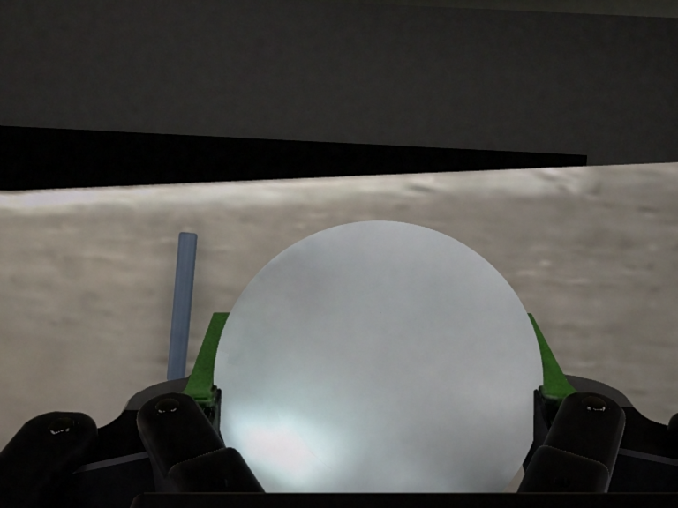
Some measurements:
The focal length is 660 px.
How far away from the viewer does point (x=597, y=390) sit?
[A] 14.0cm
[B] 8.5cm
A
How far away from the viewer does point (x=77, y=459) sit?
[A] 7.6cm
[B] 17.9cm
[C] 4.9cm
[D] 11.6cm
D
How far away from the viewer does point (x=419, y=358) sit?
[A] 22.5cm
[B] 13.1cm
B
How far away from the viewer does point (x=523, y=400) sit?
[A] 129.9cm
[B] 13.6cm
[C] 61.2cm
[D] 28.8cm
B
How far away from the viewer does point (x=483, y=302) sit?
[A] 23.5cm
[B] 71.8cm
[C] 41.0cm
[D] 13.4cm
D
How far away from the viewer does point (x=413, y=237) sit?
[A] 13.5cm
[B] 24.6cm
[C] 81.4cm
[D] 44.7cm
A
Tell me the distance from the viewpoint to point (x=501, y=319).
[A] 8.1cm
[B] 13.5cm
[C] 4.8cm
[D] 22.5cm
B
